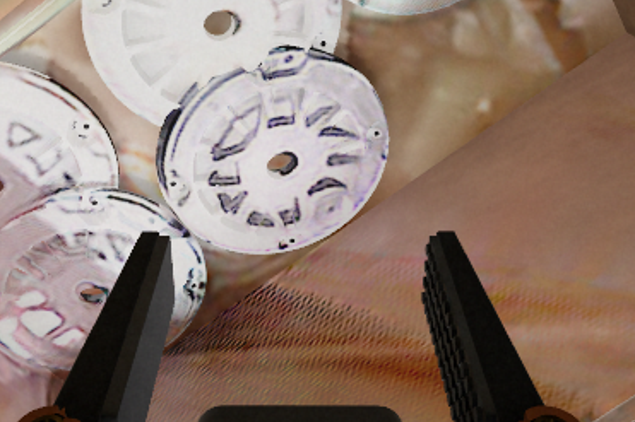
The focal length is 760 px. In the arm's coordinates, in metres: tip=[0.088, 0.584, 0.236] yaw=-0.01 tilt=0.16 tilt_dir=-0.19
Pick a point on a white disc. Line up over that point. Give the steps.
White disc: pixel (231, 140)
Spot straight below the gripper: (226, 8)
Gap right in the image ≈ -0.001 m
Gap up in the image ≈ -0.070 m
Image right, in the arm's axes = (cos(yaw), sin(yaw)) = (cos(-0.01), sin(-0.01)) = (1.000, -0.010)
Image up, in the arm's axes = (-sin(yaw), cos(yaw)) = (0.010, 1.000)
Move = gap right × image right + gap up × image up = -0.001 × (1.000, -0.010) + (-0.070) × (0.010, 1.000) = (-0.002, -0.070) m
Target = tip + move = (0.088, 0.584) + (-0.002, -0.070) = (0.086, 0.514) m
Length of the move = √((-0.002)² + (-0.070)²) = 0.070 m
Lined up before moving (within 0.02 m)? 0.070 ≥ 0.02, so no
